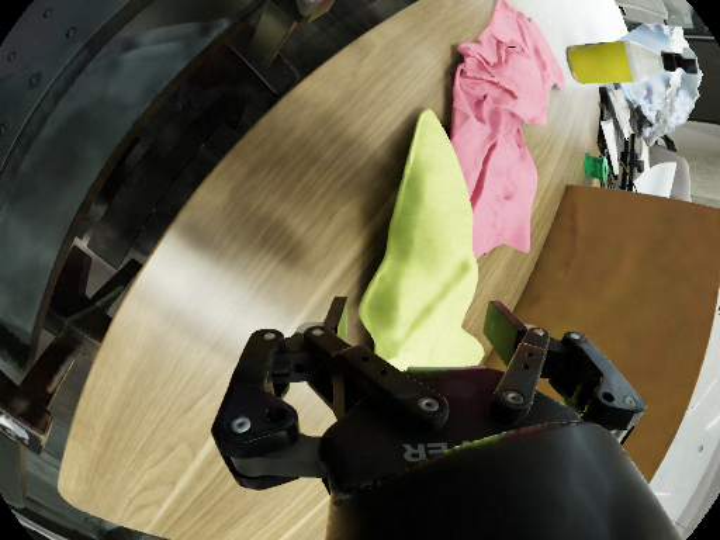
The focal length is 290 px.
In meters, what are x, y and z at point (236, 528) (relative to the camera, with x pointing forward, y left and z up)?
(0.218, 0.139, -0.292)

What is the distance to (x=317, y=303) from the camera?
0.678 ft

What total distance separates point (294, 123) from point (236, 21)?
0.260 feet

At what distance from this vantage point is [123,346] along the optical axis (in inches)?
5.58

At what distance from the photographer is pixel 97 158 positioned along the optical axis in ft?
0.267

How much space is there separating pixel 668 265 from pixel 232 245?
17.49 inches

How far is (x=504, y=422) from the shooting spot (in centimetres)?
6.8

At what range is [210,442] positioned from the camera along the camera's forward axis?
0.186 metres

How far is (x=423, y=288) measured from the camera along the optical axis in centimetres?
20.2

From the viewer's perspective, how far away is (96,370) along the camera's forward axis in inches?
5.21

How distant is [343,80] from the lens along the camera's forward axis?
17.5 centimetres

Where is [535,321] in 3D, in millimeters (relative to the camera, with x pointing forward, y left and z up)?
(321, -222, -65)

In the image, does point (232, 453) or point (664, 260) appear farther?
point (664, 260)

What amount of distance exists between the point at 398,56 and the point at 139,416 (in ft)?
1.119

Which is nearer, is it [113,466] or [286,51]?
[113,466]

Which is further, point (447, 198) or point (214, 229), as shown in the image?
point (447, 198)

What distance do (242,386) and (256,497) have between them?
9.86 inches

